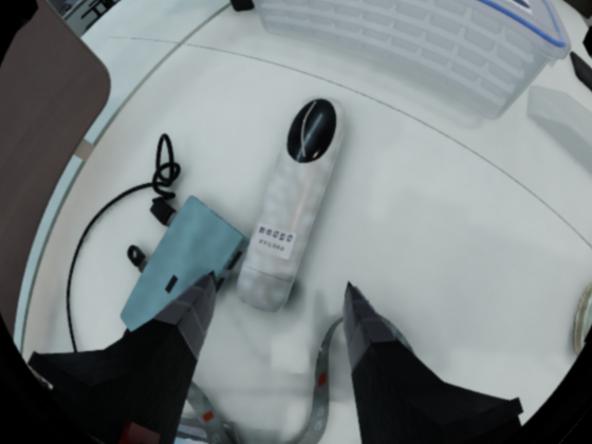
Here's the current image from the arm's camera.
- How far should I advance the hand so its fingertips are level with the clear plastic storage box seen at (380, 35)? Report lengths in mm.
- Around 137 mm
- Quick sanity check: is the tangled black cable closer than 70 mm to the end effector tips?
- No
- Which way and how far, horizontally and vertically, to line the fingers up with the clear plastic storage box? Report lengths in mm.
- 72 mm to the right, 128 mm up
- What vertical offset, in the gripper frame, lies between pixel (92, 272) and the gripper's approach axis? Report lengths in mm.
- 67 mm down
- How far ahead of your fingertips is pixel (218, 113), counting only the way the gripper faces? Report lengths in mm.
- Around 148 mm
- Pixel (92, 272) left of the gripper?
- Yes
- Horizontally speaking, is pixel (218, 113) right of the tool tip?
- No
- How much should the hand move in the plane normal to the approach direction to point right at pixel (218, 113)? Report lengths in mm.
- 71 mm to the left, 57 mm up
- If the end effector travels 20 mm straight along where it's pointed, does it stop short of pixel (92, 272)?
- Yes
